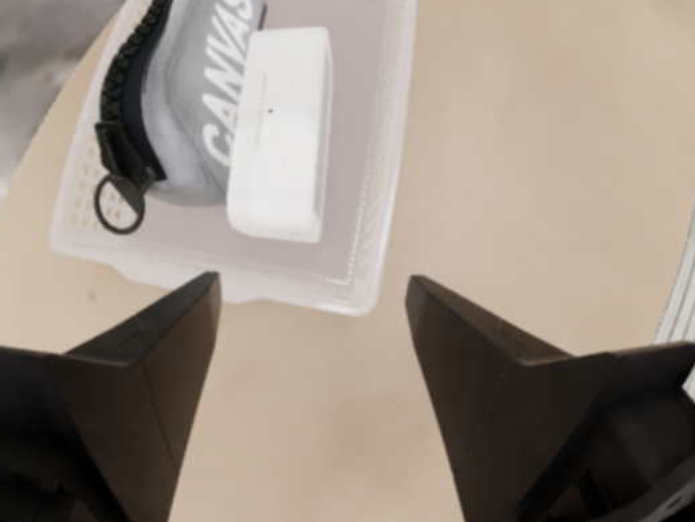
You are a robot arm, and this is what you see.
Work out how far point column 132, row 122 is from the camera's viewpoint. Report lengths in inches.
=> 7.3
From the camera's point of view, is point column 608, row 199 or the gray pouch at column 176, row 113 farther away?
=> point column 608, row 199
Find the distance between the gray pouch at column 176, row 113 and point column 608, row 199. Report lengths in inches.
=> 13.1
How far does the camera sit from point column 180, row 502, in inches?
=> 10.1
For this image, determine the depth of the white box at column 259, row 176. Report lengths in inches.
=> 7.9
In this photo, does point column 214, row 416 lie less than 6 inches from the point the shot was taken from? Write 1 for yes and 0 for no.
=> 0
